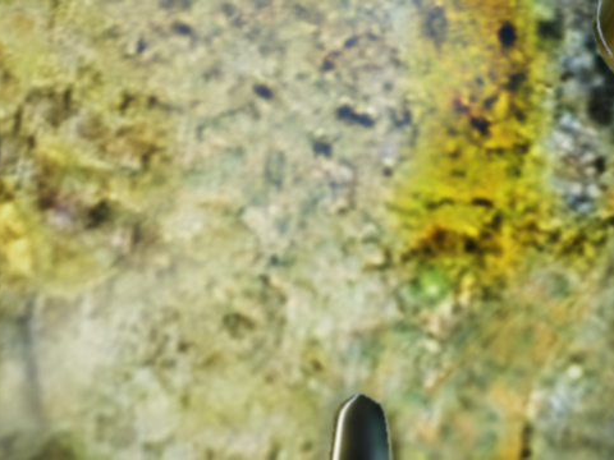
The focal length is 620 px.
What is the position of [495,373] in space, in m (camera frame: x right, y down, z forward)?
(0.060, 0.046, 0.195)

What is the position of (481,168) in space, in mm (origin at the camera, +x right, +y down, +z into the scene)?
(65, -23, 227)

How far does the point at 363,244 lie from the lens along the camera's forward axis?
218 millimetres

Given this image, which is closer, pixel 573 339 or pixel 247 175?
pixel 573 339

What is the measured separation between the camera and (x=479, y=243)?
8.45 inches

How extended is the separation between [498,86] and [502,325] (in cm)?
9.8

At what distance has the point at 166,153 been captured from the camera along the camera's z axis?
0.239m

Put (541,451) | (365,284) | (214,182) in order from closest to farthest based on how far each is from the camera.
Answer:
(541,451)
(365,284)
(214,182)

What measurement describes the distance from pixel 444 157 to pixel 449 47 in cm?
5.3

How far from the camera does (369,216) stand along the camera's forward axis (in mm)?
222

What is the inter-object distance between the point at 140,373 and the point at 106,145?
9.2 cm

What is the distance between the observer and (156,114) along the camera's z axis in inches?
9.75

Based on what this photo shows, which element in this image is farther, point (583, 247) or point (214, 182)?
point (214, 182)

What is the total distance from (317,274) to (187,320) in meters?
0.047

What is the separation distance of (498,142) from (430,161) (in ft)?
0.090

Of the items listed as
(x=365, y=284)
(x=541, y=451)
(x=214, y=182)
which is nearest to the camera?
(x=541, y=451)

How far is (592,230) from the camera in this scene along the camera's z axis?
0.701 feet

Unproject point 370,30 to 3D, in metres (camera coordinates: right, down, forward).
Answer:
(0.027, -0.084, 0.259)

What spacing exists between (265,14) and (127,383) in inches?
6.34

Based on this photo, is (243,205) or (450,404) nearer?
(450,404)

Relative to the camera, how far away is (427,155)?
0.231 meters

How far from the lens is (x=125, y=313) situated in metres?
0.213

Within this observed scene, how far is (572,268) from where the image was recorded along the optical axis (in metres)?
0.208
